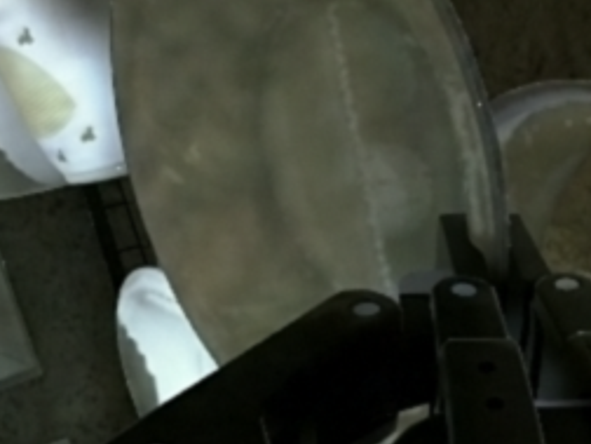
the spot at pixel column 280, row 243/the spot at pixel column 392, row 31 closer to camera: spot at pixel column 392, row 31
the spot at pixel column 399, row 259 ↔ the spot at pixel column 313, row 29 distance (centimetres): 8
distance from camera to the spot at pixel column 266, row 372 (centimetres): 10
